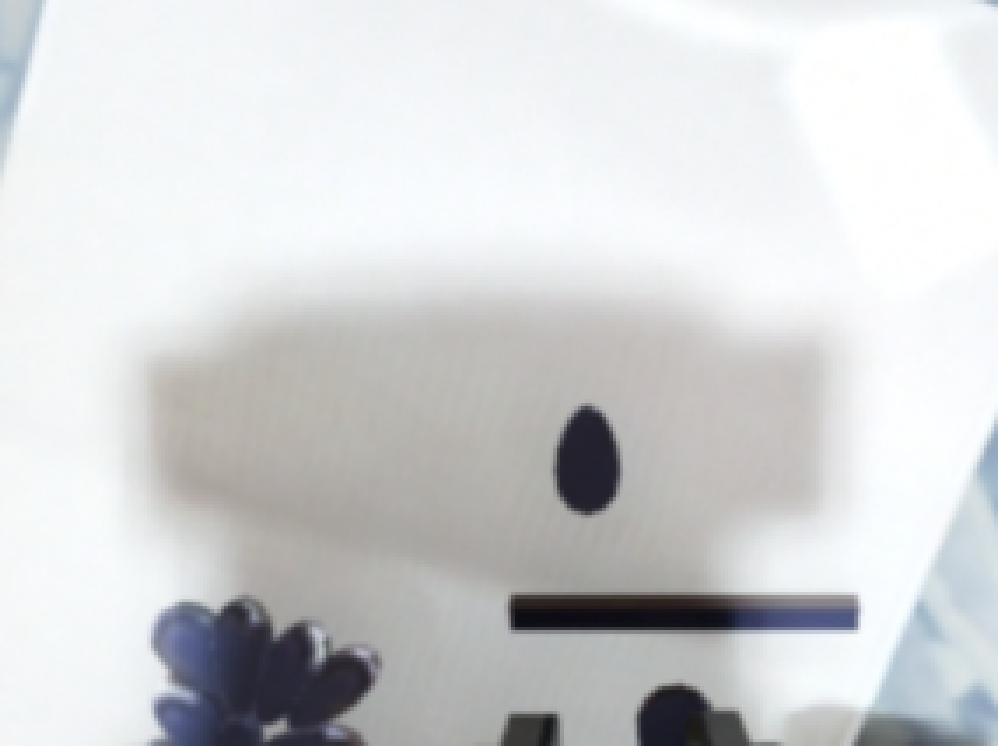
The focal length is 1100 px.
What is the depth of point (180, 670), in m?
0.165
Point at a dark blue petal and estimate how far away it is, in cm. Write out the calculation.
Pixel: (586, 450)
Edge pixels: (586, 407), (586, 513)
Size in the image = 513 - 407 = 106 px
True size ~ 1.5 cm
Distance = focal length * true size / size in the image = 1100 * 1.5 / 106 = 15.6 cm
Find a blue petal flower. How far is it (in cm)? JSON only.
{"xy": [218, 726], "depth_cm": 16.6}
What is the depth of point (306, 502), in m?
0.165
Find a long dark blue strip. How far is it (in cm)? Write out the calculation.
Pixel: (576, 607)
Edge pixels: (508, 612), (860, 612)
Size in the image = 860 - 508 = 352 px
True size ~ 5.2 cm
Distance = focal length * true size / size in the image = 1100 * 5.2 / 352 = 16.2 cm
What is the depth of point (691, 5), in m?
0.151
